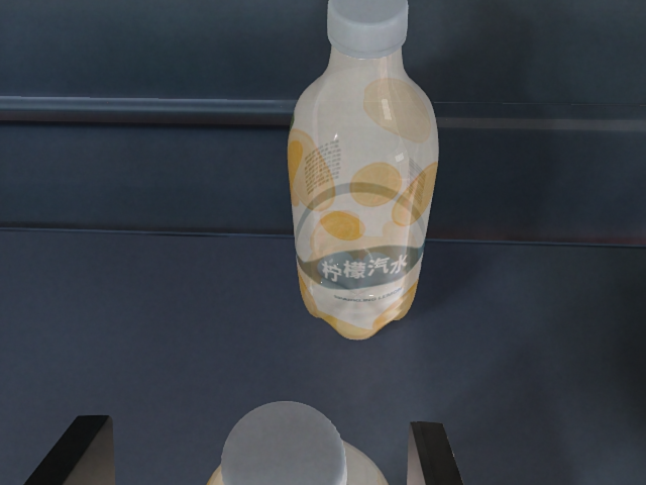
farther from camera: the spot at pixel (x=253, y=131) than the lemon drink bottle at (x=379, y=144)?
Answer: yes
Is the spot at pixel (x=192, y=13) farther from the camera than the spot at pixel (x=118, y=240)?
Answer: no
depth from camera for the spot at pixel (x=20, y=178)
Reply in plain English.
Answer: 17.7 inches or so.
